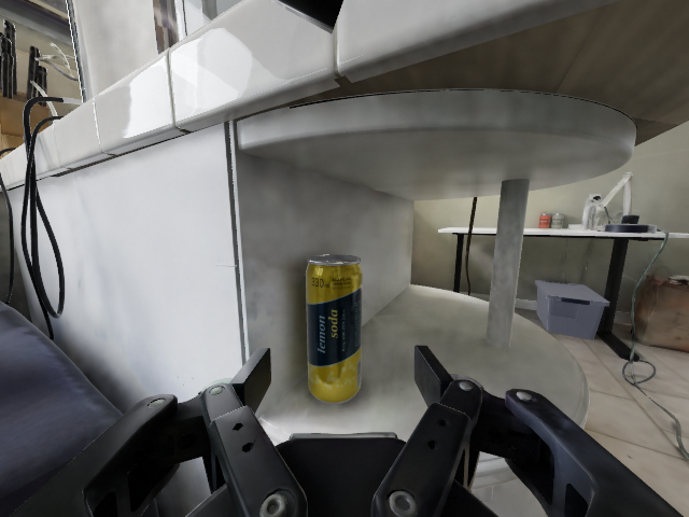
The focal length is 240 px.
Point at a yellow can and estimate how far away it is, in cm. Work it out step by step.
Position in the image: (342, 322)
Opposite edges: (334, 254), (334, 404)
Size in the image = 404 - 254 = 150 px
Actual size: about 15.0 cm
Depth = focal length * actual size / size in the image = 240 * 15.0 / 150 = 24.0 cm
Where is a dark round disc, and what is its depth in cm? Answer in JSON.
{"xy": [633, 227], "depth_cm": 126.7}
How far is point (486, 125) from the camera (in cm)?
14.1
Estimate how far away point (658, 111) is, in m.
0.166
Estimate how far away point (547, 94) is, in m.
0.141
